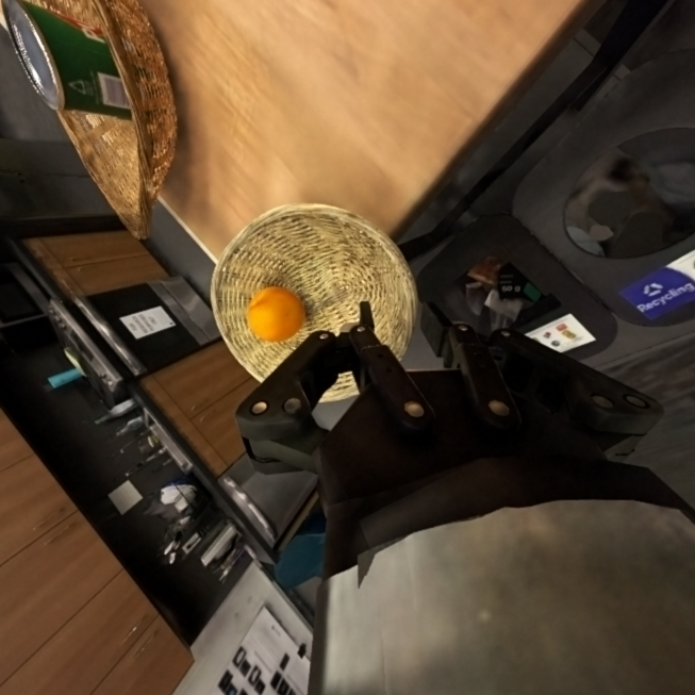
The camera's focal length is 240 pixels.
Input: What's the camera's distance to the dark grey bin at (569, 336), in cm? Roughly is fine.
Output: 52 cm
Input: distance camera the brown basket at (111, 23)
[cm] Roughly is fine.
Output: 15 cm
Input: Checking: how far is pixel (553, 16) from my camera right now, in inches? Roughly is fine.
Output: 4 in
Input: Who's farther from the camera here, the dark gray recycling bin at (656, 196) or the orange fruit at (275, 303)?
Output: the dark gray recycling bin
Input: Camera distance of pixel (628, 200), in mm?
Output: 524 mm
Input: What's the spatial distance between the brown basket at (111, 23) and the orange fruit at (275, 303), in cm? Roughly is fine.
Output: 23 cm
